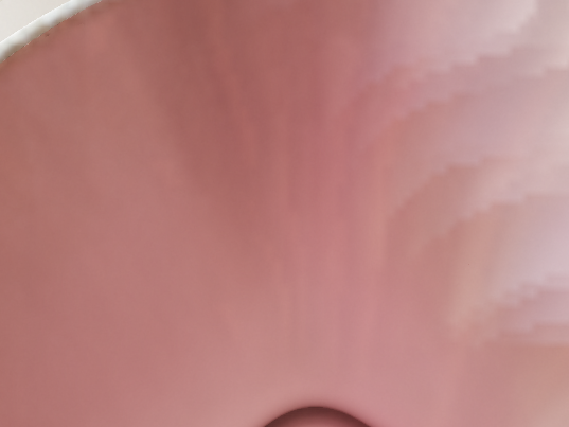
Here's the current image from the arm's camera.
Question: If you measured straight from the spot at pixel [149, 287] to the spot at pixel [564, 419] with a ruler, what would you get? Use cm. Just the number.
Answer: 7.0

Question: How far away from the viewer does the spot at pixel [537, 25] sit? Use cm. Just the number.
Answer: 6.2

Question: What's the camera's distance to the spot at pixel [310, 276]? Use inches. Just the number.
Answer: 4.4

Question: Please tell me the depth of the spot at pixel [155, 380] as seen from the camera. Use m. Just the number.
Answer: 0.096

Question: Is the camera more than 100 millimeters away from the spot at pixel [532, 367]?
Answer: No.

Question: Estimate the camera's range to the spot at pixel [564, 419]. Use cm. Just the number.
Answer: 7.5

